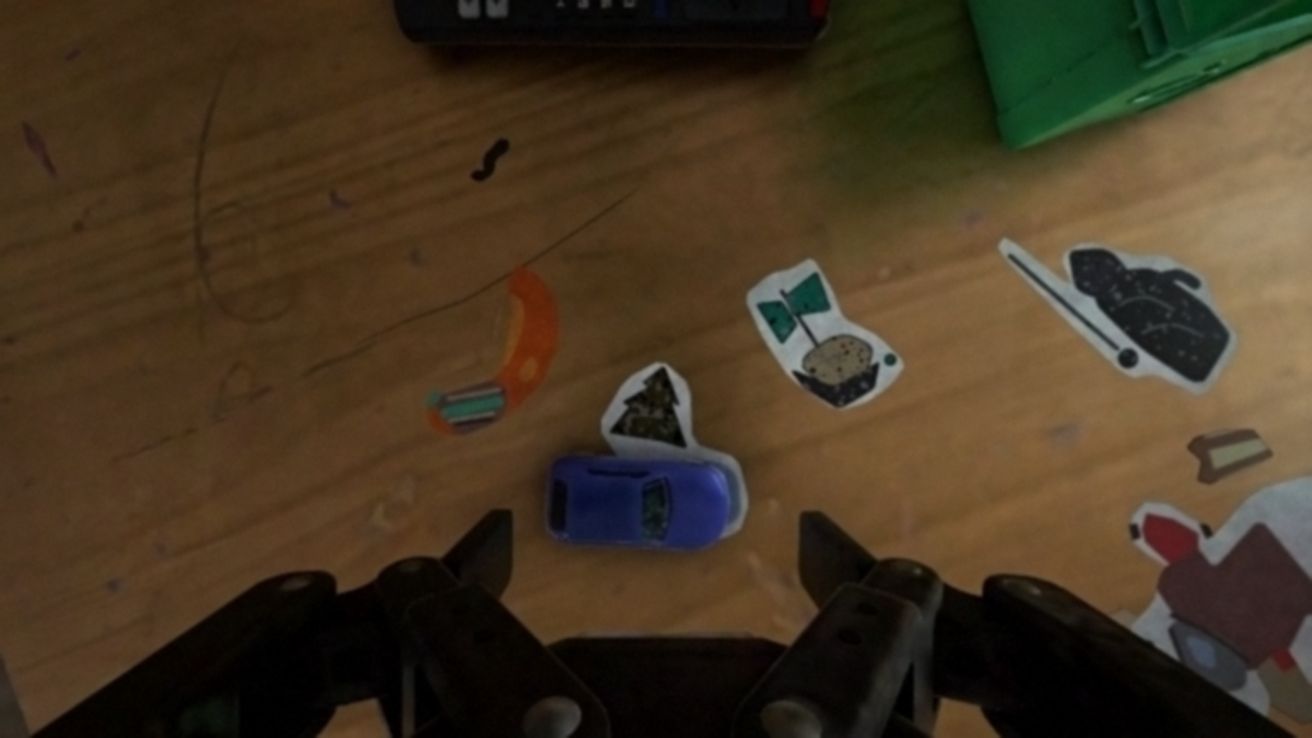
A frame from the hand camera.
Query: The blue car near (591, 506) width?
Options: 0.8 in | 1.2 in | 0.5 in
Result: 1.2 in
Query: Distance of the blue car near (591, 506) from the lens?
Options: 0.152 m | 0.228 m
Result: 0.152 m
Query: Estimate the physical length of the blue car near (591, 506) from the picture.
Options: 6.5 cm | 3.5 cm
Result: 6.5 cm
